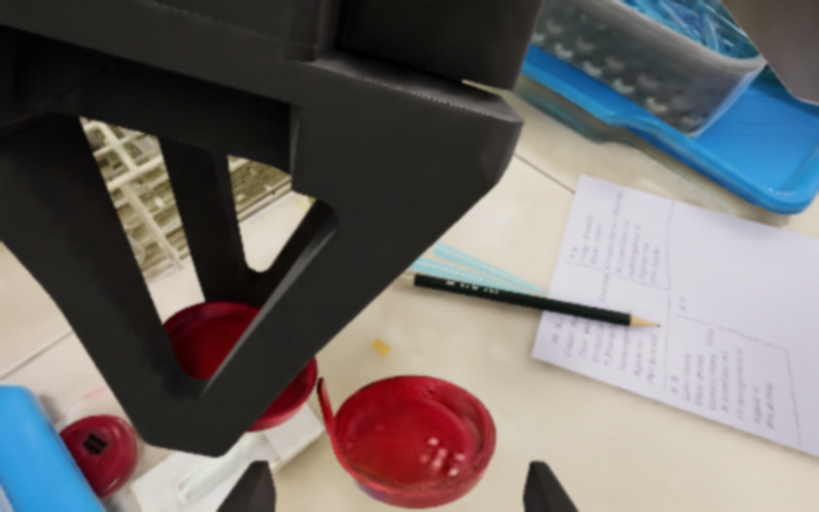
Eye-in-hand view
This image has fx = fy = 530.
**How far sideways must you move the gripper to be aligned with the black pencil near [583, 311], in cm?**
9.4 to the right

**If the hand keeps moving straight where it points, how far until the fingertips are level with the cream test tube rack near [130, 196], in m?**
0.153

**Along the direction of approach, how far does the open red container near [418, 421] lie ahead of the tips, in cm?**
1.5

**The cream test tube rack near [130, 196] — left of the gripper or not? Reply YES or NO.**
YES

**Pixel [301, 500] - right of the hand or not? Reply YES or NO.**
NO

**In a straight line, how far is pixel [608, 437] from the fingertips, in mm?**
173

